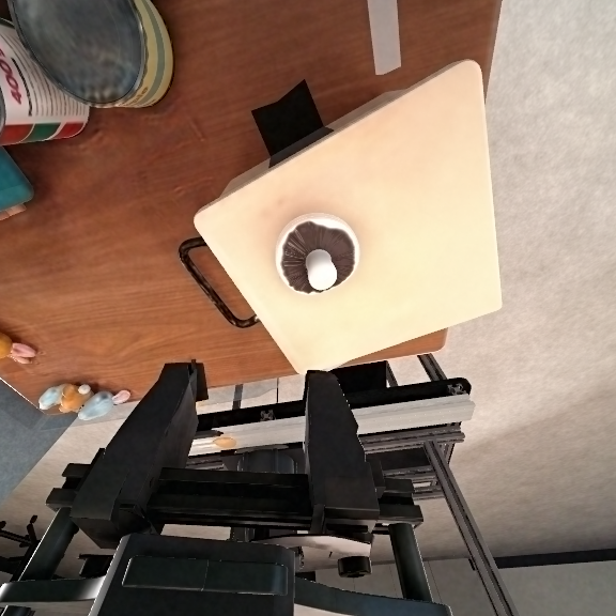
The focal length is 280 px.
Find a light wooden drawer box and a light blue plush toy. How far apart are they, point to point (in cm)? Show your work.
Light wooden drawer box: at (435, 263), depth ~ 16.9 cm
Light blue plush toy: at (80, 398), depth ~ 37.2 cm
Offset across the image ~ 39.6 cm
Depth offset = 37.2 - 16.9 = 20.3 cm
Total distance = sqrt(offset across the image**2 + depth offset**2) = sqrt(39.6**2 + 20.3**2) = 44.5 cm
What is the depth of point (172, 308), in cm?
31.1
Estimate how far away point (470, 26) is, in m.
0.182
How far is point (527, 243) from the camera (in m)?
0.971
